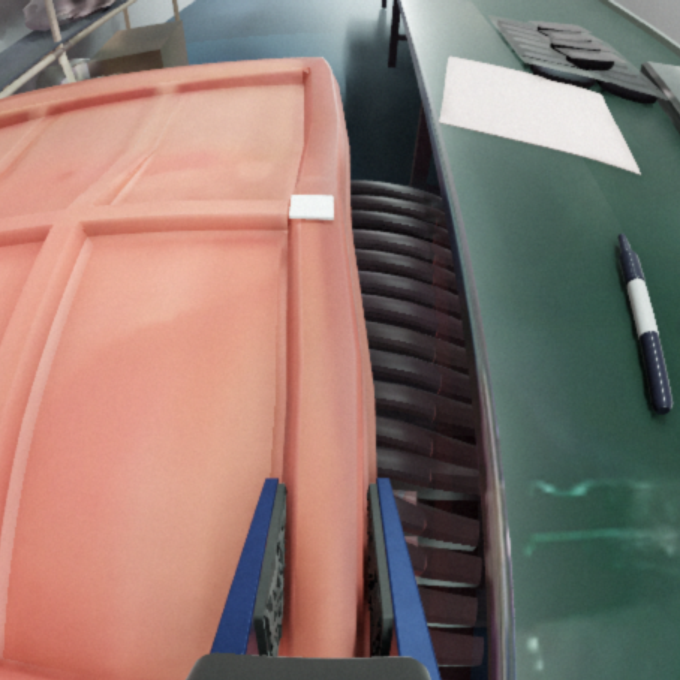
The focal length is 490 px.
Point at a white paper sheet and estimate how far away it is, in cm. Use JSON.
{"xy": [590, 132], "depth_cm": 38.9}
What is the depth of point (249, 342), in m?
0.172
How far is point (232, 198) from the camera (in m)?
0.234
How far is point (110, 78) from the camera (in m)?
0.337
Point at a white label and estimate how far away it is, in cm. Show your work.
Location: (313, 204)
Edges: (290, 207), (333, 207)
Size in pixels = 333 - 290 = 43 px
Physical size ~ 1.7 cm
Distance from the camera = focal length * physical size / size in pixels = 490 * 1.7 / 43 = 19.4 cm
